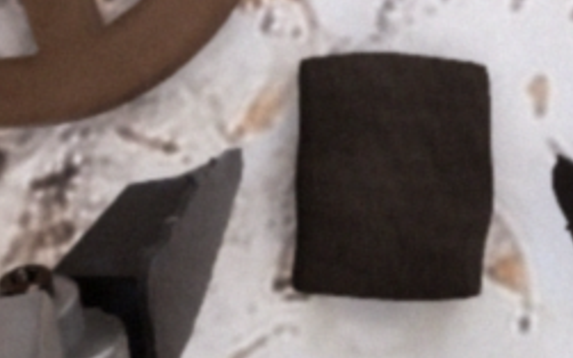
(1) I'm wondering how far the dark brown curved block at (x=428, y=156) is from point (x=553, y=1).
Solution: ~52 mm.
(2) Tell me how far into the scene point (x=323, y=181) sits, measured from the camera.
Solution: ~130 mm.
(3) How far does the dark brown curved block at (x=428, y=156) lie from the point of view of this shot?
Solution: ~127 mm.
(4) What's the depth to point (x=307, y=231)?
Solution: ~134 mm.
